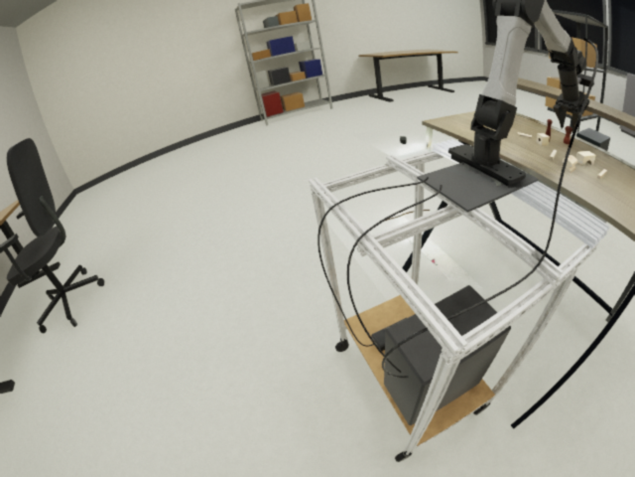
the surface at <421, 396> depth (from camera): 21.0 in
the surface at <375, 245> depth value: 18.3 in
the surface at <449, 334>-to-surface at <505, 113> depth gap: 6.9 in
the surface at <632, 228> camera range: 14.0 in
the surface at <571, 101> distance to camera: 22.7 in
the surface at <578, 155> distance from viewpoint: 22.0 in
